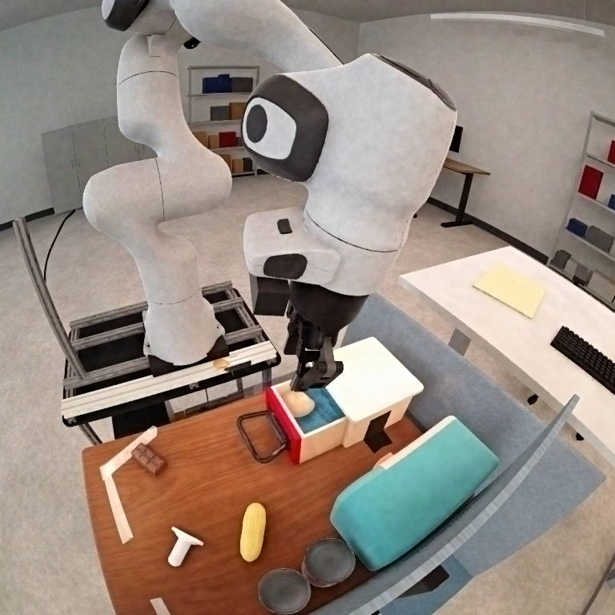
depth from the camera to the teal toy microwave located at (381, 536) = 277 mm
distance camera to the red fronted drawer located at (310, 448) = 471 mm
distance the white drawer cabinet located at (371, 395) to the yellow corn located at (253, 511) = 254 mm
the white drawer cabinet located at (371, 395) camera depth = 489 mm
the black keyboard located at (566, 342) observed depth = 653 mm
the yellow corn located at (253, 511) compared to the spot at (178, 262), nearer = The yellow corn located at (253, 511)
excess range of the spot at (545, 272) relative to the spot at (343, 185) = 836 mm
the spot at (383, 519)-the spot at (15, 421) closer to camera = The spot at (383, 519)
